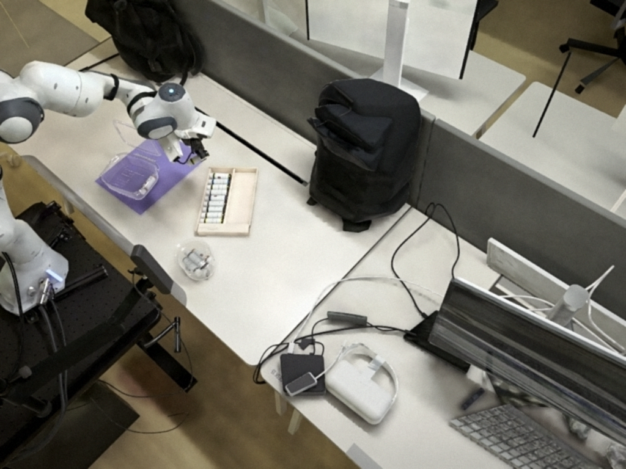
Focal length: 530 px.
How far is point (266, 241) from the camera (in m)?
1.778
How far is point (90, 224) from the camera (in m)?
2.744
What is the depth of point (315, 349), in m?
1.546
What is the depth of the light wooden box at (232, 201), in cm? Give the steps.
Actual size ≈ 18.9 cm
Edge pixels: (202, 197), (254, 204)
Apparent size = sqrt((254 - 202)^2 + (204 - 197)^2) = 52 px
Distance = focal length * actual size / apparent size = 530 * 18.9 / 52 = 192.6 cm
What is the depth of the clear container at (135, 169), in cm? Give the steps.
Actual size ≈ 18.6 cm
Edge pixels: (107, 164), (155, 183)
Apparent size = sqrt((155 - 107)^2 + (183 - 164)^2) = 52 px
Distance = focal length * actual size / apparent size = 530 * 18.6 / 52 = 189.6 cm
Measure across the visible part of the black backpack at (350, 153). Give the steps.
Actual size ≈ 32.9 cm
Edge pixels: (316, 147), (413, 164)
Apparent size = sqrt((413 - 316)^2 + (164 - 147)^2) = 98 px
